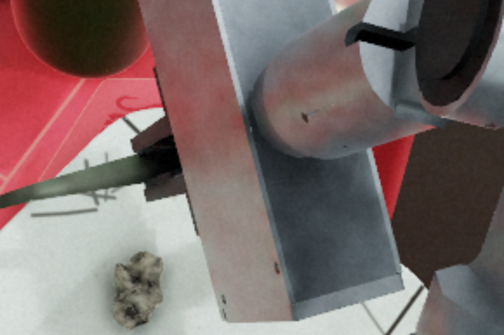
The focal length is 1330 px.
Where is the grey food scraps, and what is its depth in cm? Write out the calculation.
Pixel: (129, 276)
Edge pixels: (138, 251), (138, 326)
Span in the image = 326 - 251 = 75 px
True span ≈ 4.0 cm
Distance from the camera = focal length × true span / span in the image = 1330 × 4.0 / 75 = 70.9 cm
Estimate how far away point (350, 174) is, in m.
0.461
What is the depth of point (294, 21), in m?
0.456
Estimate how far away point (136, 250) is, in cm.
68.4
